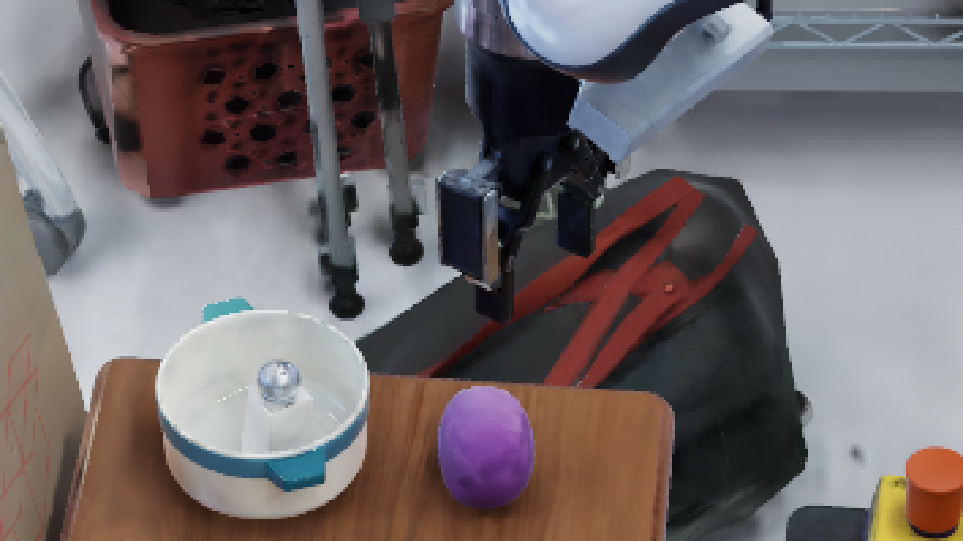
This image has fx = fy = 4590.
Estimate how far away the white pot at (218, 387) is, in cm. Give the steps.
Physical span: about 12.3 cm
Opposite edges: (158, 407), (369, 407)
Apparent span = 369 - 158 = 211 px
Depth = focal length * physical span / apparent span = 4590 * 12.3 / 211 = 267.6 cm
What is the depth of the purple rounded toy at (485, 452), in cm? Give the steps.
Physical span: about 7.0 cm
Opposite edges: (485, 386), (485, 507)
Apparent span = 507 - 386 = 121 px
Depth = focal length * physical span / apparent span = 4590 * 7.0 / 121 = 265.5 cm
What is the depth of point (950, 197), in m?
4.01
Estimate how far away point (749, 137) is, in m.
4.07
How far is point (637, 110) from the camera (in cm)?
235.4
